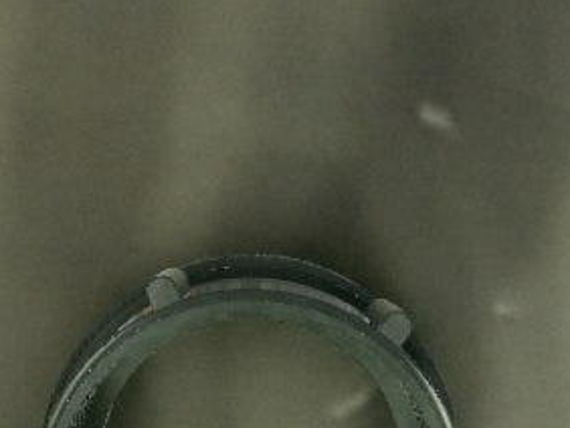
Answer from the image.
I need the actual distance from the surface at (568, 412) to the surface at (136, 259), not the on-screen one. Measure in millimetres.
roughly 67 mm
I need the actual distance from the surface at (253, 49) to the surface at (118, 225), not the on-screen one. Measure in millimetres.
roughly 32 mm
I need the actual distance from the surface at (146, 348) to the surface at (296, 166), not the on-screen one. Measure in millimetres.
roughly 35 mm
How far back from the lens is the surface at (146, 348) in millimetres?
roughly 130 mm
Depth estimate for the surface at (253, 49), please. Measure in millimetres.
roughly 146 mm
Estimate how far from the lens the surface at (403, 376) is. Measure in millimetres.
roughly 115 mm
